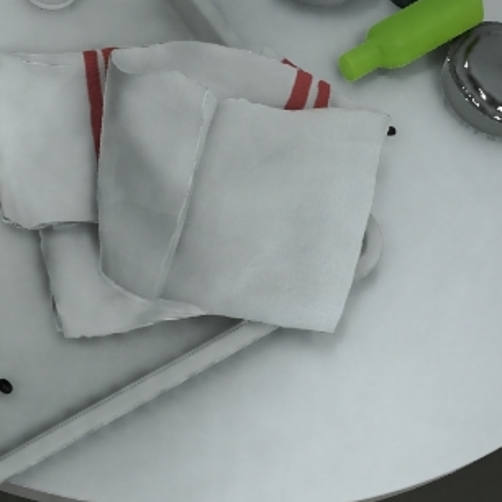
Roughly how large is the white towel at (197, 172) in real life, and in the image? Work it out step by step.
True size ≈ 18.4 cm
Edges: (100, 155), (372, 204)
Size in pixels = √((372 - 100)² + (204 - 155)²) = 276 px
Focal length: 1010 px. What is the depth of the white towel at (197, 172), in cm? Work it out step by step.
Distance = focal length × true size / size in pixels = 1010 × 18.4 / 276 = 67.3 cm
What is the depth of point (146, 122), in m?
0.641
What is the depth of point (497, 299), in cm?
74.2
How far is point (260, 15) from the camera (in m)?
0.802
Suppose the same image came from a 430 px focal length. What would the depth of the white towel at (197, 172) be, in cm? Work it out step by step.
Distance = focal length × true size / size in pixels = 430 × 18.4 / 276 = 28.7 cm
